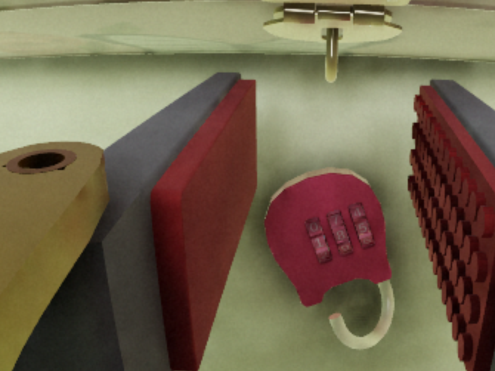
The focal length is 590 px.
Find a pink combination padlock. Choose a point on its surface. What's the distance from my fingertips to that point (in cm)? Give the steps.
Where the fingertips would meet: pixel (333, 140), depth ≈ 10.7 cm
Pink combination padlock: pixel (328, 212), depth ≈ 14.8 cm
Forward = object depth - fingertip depth = 14.8 - 10.7 = 4.1 cm
Right of the fingertips ≈ -0.1 cm
Down from the fingertips ≈ 1.5 cm
Straight-line distance = √(forward² + right² + down²) = √(4.1² + (-0.1)² + 1.5²) = 4.4 cm
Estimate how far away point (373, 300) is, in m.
0.16
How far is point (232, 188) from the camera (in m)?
0.08
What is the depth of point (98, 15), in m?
0.10
